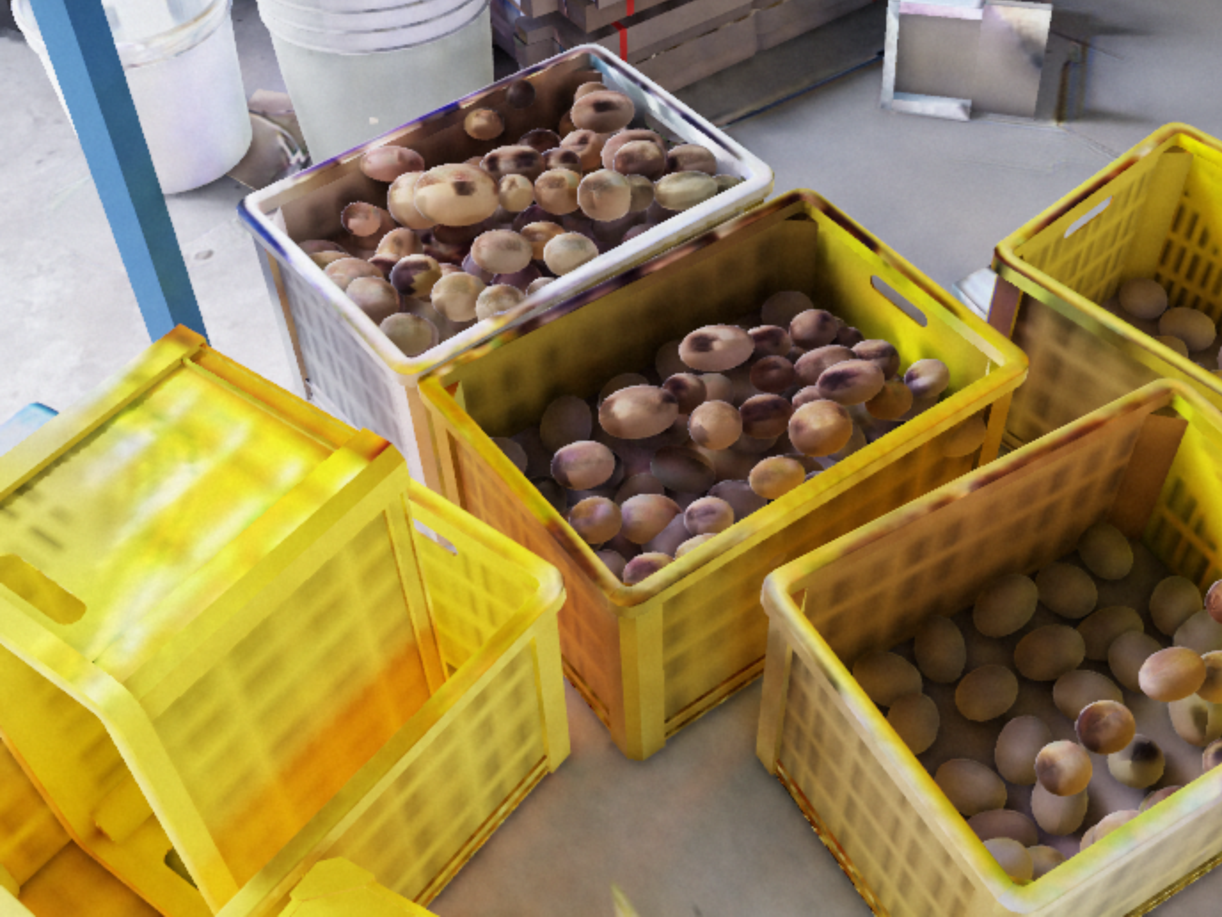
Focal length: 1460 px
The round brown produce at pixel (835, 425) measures six centimetres across.
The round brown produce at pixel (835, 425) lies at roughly one hundred thirty-seven centimetres from the camera.
